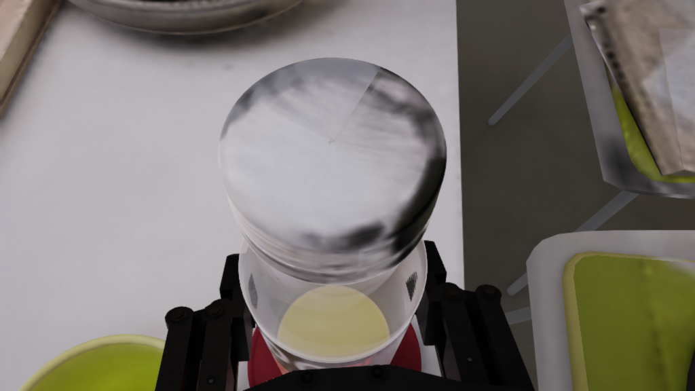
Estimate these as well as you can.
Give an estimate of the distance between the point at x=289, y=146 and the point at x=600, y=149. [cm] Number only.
70.8

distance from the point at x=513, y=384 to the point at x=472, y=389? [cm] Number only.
1.1

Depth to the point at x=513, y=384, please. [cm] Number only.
12.4

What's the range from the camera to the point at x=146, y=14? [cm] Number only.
34.3

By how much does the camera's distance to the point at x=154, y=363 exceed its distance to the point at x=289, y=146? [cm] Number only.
12.6

